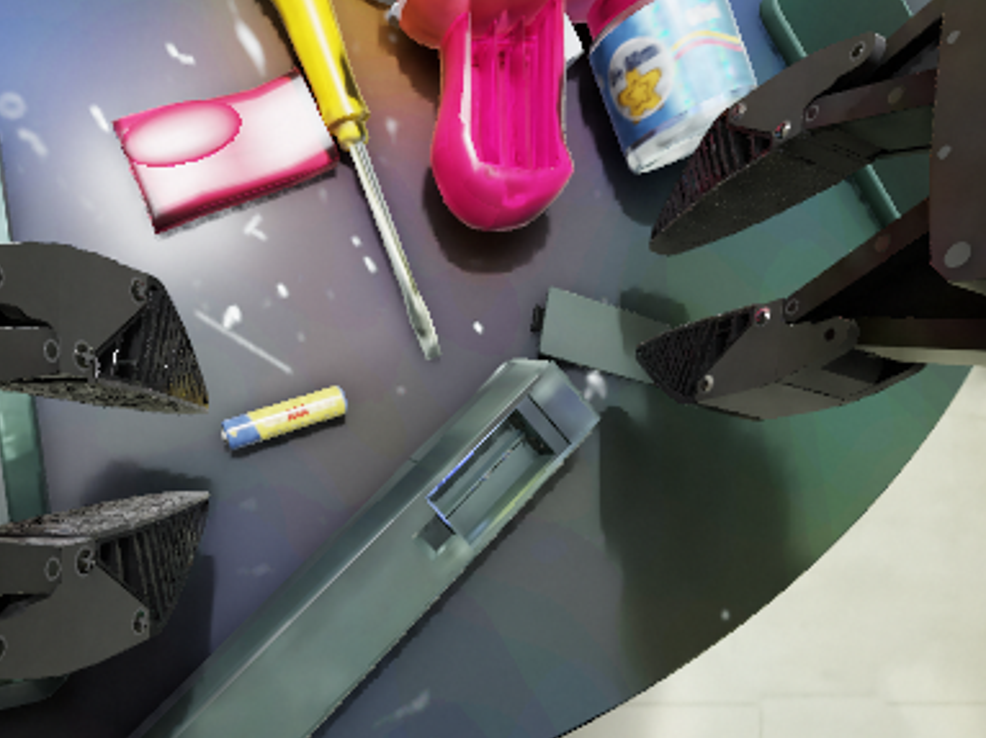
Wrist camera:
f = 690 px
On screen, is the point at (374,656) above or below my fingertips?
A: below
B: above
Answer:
A
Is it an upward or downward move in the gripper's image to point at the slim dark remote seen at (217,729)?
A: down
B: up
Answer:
A
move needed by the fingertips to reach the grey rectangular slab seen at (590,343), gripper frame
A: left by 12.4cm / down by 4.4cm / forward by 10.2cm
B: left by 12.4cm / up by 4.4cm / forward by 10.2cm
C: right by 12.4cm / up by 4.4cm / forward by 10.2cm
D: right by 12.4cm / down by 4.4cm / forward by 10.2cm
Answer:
C
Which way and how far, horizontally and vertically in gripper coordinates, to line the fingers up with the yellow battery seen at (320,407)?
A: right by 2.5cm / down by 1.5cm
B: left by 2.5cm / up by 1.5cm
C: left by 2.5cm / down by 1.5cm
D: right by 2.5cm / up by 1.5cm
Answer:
D
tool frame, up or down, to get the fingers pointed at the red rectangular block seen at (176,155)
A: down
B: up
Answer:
B
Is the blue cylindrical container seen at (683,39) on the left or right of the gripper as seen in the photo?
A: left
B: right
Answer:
B
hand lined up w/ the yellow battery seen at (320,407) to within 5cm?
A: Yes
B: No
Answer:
A
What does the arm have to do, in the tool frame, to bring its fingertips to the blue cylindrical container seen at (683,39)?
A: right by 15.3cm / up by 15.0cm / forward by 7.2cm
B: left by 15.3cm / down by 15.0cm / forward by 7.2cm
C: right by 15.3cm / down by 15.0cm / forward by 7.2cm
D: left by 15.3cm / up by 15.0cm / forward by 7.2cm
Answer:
A
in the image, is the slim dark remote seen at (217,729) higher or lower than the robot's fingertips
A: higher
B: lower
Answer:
B
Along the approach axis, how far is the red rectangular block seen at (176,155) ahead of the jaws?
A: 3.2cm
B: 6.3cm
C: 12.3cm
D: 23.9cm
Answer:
A
